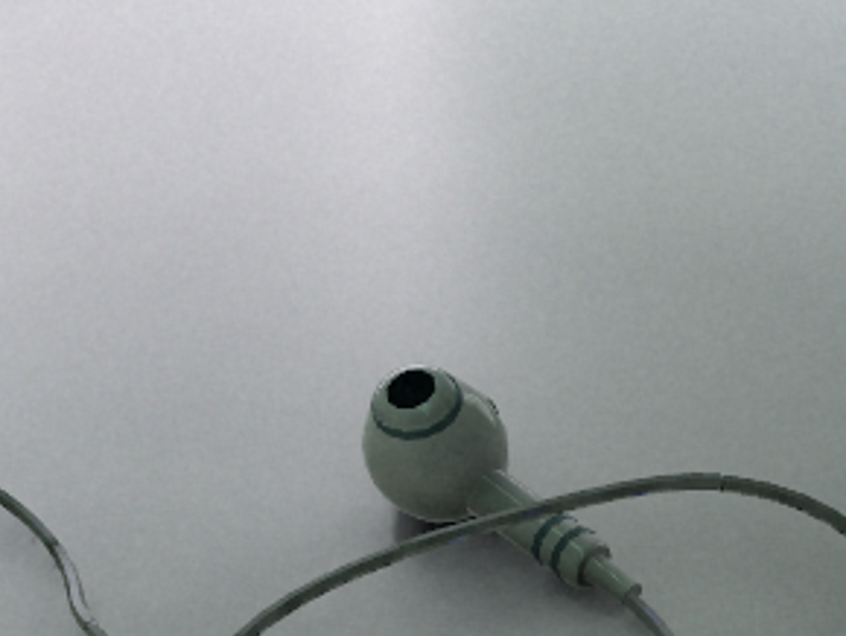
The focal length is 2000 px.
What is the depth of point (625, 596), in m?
0.18
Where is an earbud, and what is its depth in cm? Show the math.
Location: (415, 436)
Edges: (373, 484), (501, 418)
Span in pixels = √((501 − 373)² + (484 − 418)²) = 144 px
Physical span ≈ 1.4 cm
Distance = focal length × physical span / span in pixels = 2000 × 1.4 / 144 = 19.4 cm
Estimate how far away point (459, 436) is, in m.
0.19
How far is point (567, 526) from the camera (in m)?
0.18
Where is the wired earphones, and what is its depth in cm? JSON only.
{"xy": [631, 605], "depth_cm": 17.9}
